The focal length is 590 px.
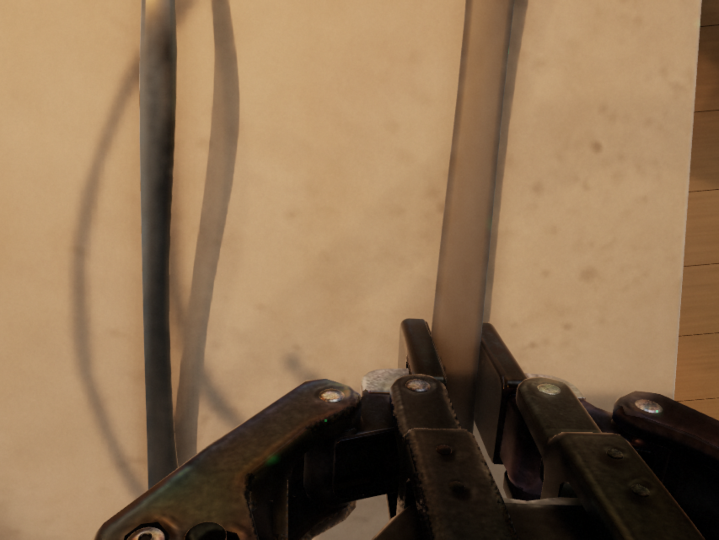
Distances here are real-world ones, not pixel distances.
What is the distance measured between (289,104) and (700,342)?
1243 millimetres

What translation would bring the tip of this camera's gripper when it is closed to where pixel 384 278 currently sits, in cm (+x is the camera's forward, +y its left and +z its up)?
(3.0, 1.5, 2.1)

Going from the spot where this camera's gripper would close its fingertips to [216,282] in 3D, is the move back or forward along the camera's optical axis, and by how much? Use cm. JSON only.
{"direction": "forward", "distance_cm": 2.8}

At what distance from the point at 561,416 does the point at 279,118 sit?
0.122 meters

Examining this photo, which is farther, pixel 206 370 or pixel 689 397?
pixel 689 397

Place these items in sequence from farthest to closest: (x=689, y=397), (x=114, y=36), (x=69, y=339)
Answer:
(x=689, y=397) > (x=69, y=339) > (x=114, y=36)

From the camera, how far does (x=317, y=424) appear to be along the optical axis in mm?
109

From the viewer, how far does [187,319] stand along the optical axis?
0.663 ft

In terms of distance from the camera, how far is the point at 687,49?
18.5 centimetres

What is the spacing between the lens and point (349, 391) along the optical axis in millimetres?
120

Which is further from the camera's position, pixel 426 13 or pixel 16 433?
pixel 16 433

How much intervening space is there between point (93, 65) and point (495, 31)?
12.2 cm

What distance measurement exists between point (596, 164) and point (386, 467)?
0.414 ft

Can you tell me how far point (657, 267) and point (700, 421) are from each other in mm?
98

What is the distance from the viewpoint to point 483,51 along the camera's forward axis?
0.134 meters

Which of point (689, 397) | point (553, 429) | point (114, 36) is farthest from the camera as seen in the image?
point (689, 397)

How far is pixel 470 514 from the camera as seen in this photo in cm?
8.2

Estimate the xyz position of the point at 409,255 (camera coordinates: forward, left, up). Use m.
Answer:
(0.199, -0.017, 0.005)

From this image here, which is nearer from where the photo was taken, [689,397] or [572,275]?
[572,275]

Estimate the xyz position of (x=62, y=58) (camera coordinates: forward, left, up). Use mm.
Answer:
(179, 92, 65)

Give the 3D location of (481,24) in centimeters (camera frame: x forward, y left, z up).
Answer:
(13.3, -2.7, 5.4)

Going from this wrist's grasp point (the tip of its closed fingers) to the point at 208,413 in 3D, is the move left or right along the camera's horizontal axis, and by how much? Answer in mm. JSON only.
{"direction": "left", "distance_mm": 78}

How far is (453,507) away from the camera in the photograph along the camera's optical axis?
8.3 cm

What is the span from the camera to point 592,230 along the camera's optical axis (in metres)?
0.199

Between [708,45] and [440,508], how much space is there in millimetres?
1211

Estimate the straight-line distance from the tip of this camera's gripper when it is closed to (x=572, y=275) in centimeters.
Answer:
6.2

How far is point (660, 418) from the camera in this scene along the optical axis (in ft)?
0.384
